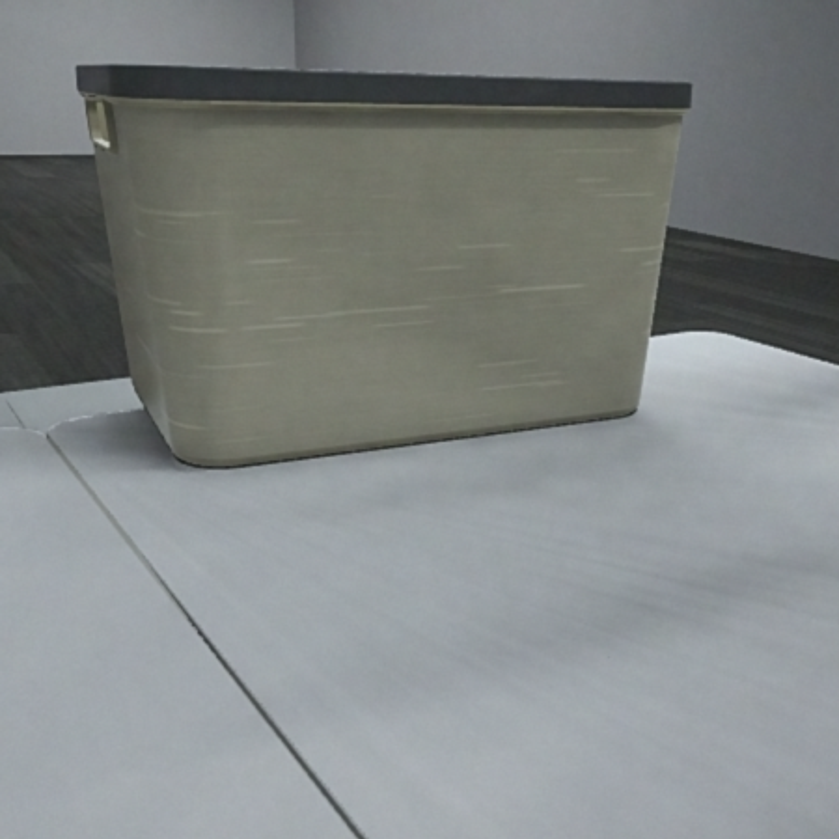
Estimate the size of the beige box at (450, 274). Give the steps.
Physical size ~ 34.1 cm
Endpoints: (112, 264), (657, 281)
Size in pixels = sqrt((657 - 112)**2 + (281 - 264)**2) = 545 px
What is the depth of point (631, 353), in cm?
68.5
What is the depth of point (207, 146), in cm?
51.9
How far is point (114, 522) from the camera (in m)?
0.519
